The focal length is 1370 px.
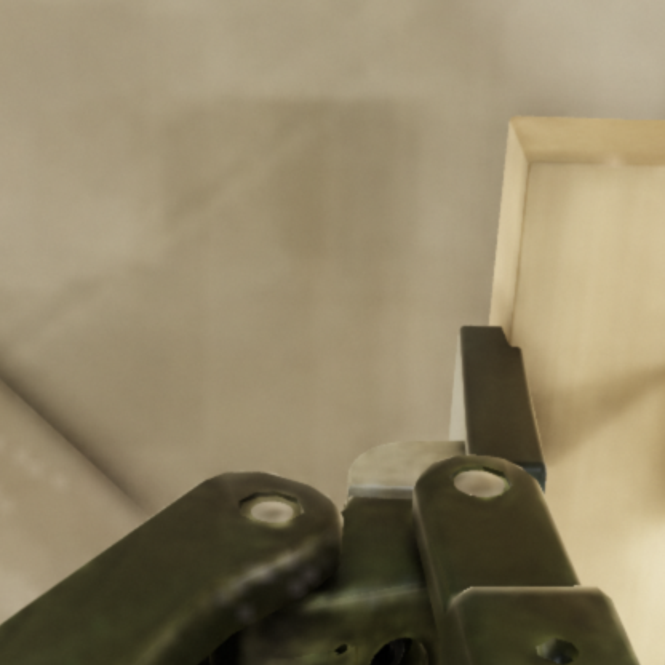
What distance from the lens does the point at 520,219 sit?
0.15m

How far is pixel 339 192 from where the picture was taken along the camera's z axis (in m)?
0.21

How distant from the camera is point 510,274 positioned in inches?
6.20

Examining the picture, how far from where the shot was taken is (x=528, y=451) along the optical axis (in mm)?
135

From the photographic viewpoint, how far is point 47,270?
8.59 inches

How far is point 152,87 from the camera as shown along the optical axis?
202mm

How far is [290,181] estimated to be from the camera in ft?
0.68

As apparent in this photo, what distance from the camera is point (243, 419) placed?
230 millimetres

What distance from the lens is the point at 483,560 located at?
0.364 ft
